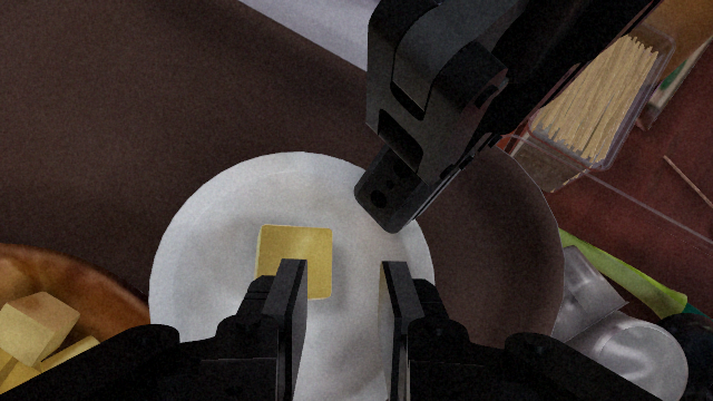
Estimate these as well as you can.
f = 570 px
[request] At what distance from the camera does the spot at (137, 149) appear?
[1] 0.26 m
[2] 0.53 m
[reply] [1]
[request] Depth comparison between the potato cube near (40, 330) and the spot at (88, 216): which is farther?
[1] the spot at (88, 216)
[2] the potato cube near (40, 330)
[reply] [1]
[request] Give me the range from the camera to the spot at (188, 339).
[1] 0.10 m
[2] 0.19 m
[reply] [2]
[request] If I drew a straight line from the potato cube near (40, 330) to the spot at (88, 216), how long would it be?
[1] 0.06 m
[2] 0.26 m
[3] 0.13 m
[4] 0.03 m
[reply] [1]
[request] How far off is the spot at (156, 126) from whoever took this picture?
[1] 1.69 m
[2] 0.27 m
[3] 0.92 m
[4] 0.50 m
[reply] [2]
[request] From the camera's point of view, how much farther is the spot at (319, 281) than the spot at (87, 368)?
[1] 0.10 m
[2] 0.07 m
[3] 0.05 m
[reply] [1]
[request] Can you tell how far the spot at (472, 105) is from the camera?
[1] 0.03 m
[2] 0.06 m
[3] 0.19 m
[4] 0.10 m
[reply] [4]
